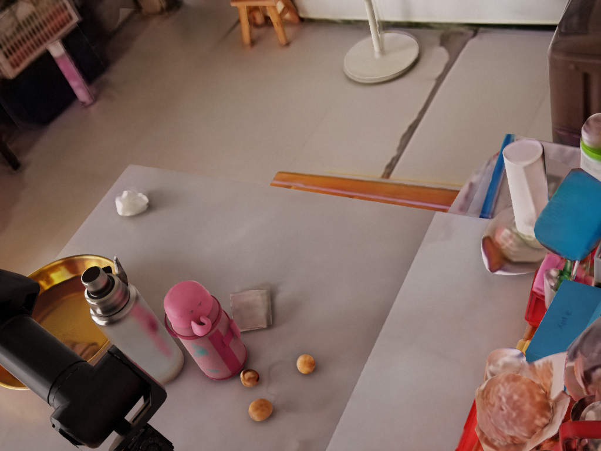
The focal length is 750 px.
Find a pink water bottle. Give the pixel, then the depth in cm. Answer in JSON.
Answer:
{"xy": [225, 357], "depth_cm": 128.7}

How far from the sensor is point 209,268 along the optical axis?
152.9 cm

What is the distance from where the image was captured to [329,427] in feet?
3.969

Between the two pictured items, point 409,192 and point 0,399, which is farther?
point 409,192

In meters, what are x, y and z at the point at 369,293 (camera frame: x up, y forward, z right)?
(-0.125, 1.367, 0.126)

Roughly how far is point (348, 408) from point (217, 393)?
243mm

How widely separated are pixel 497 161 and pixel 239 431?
0.759 metres

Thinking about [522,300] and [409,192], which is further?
[409,192]

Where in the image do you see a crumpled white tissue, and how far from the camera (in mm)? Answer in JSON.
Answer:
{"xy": [131, 205], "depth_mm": 1696}

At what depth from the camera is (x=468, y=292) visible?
1.307 meters

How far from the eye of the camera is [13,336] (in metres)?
1.028

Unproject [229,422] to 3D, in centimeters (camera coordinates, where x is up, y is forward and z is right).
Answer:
(-33.4, 127.0, -12.0)

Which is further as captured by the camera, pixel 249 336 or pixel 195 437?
pixel 249 336

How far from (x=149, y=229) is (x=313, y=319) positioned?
494mm

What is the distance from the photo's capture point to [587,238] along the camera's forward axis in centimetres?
107.2

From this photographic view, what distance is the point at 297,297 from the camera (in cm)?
141.0

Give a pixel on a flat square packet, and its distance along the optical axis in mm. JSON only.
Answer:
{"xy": [245, 314], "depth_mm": 1393}

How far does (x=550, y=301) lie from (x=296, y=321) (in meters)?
0.458

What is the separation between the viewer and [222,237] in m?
1.579

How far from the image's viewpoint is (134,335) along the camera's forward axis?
1256 mm
